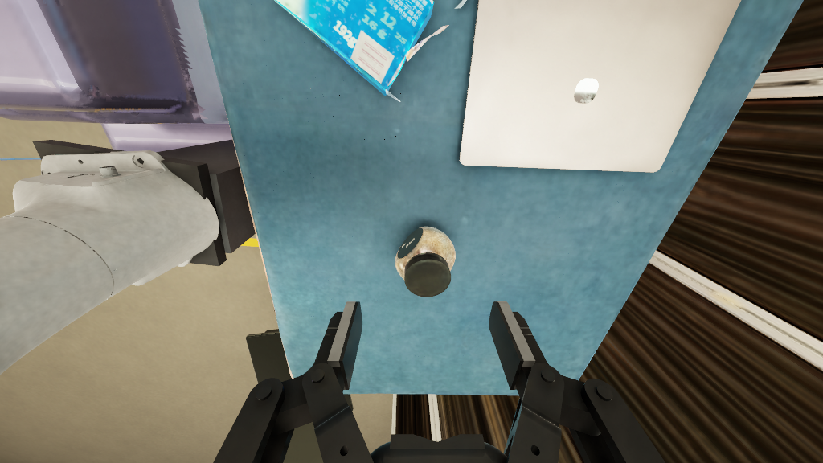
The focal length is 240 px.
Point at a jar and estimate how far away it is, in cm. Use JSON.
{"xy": [407, 251], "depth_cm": 36.5}
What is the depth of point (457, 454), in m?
0.08
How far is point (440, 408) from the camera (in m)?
1.12
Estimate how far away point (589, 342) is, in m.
0.55
